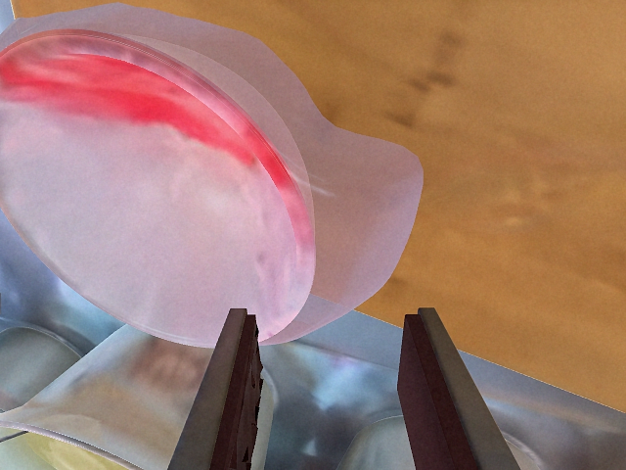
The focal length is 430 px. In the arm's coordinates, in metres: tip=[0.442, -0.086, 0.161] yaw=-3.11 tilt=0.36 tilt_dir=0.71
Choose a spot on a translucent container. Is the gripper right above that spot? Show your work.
Translucent container: pixel (120, 186)
Going straight down, the gripper lands at: (379, 201)
Offset right in the picture: about -0.124 m
Offset up in the picture: about -0.029 m, after correcting for the viewing angle (in raw pixels, the point is above the landing spot)
Picture right, in the arm's axes = (cos(yaw), sin(yaw)) = (cos(-3.11), sin(-3.11)) = (-1.000, -0.032)
Picture up, in the arm's axes = (-sin(yaw), cos(yaw)) = (0.032, -1.000)
Move = offset right * picture right + offset up * picture up = -0.124 * (-1.000, -0.032) + (-0.029) * (0.032, -1.000) = (0.123, 0.033) m
Goal = tip + move = (0.442, -0.086) + (0.123, 0.033) = (0.565, -0.053) m
Length of the move = sqrt(0.123^2 + 0.033^2) = 0.127 m
Lined up (within 0.02 m)? 0.127 >= 0.02, so no
